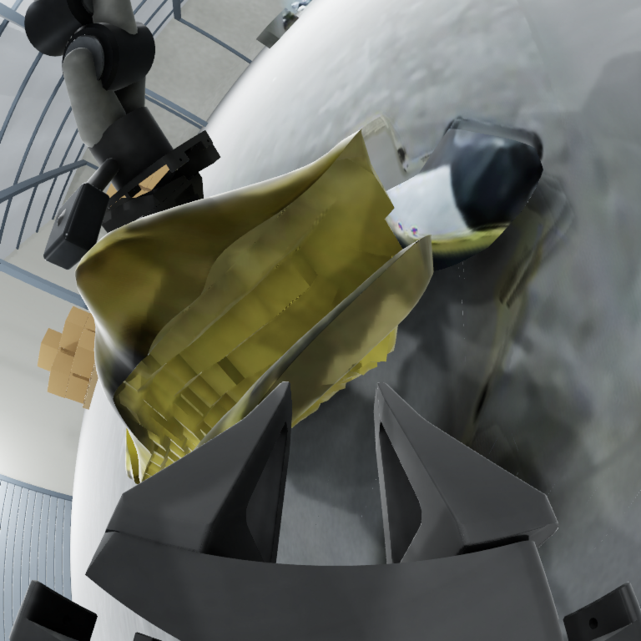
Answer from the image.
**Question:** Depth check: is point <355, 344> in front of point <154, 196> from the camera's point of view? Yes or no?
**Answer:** yes

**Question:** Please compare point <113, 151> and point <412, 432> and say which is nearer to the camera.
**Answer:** point <412, 432>

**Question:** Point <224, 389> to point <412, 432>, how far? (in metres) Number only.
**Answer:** 0.176

